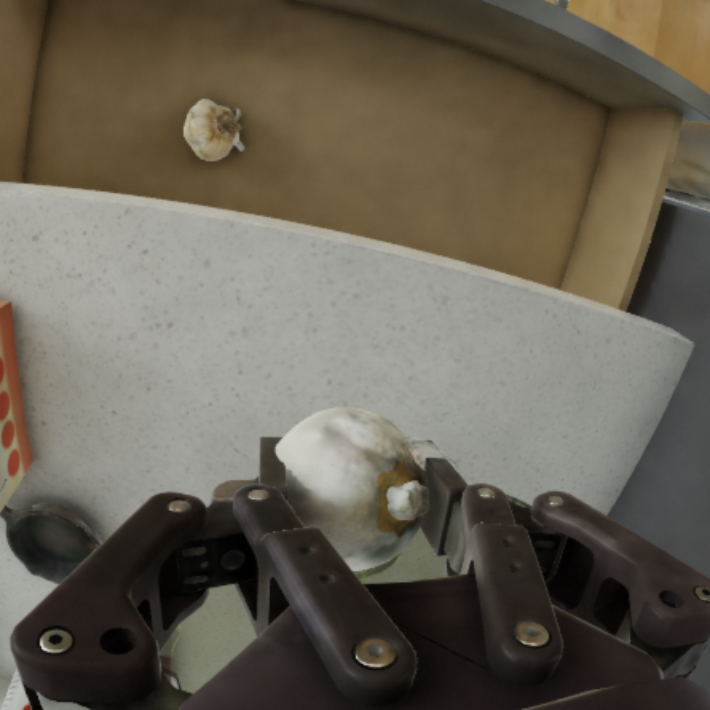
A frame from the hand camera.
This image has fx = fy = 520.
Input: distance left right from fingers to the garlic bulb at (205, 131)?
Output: 7.2 centimetres left, roughly.
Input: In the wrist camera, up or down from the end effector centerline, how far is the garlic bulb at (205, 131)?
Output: You need 17.0 centimetres up.
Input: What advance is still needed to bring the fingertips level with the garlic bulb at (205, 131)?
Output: Around 30.4 centimetres forward.
